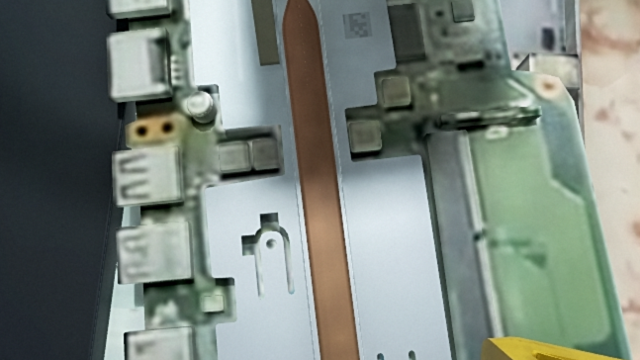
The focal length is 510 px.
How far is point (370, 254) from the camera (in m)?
0.112
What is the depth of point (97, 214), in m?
0.124
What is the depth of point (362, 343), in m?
0.108
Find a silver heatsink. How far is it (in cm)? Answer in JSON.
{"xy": [305, 85], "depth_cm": 11.8}
